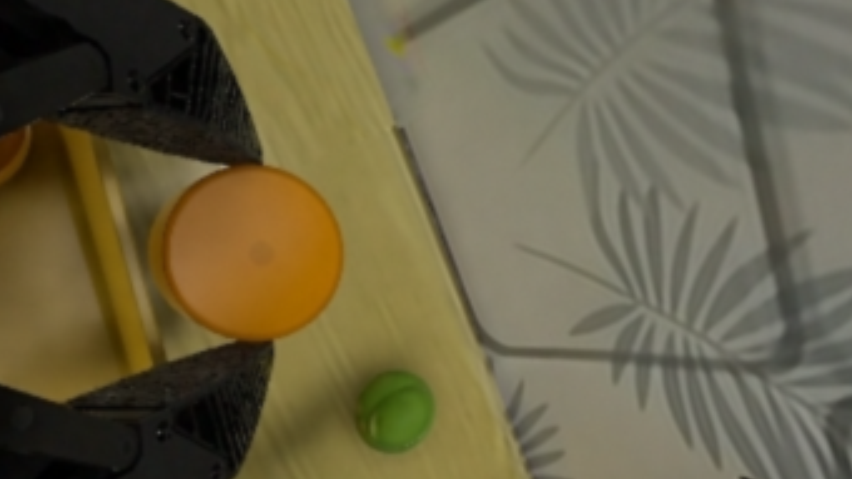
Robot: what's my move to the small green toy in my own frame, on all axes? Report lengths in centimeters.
1.6 centimetres to the right, 9.1 centimetres down and 11.4 centimetres forward
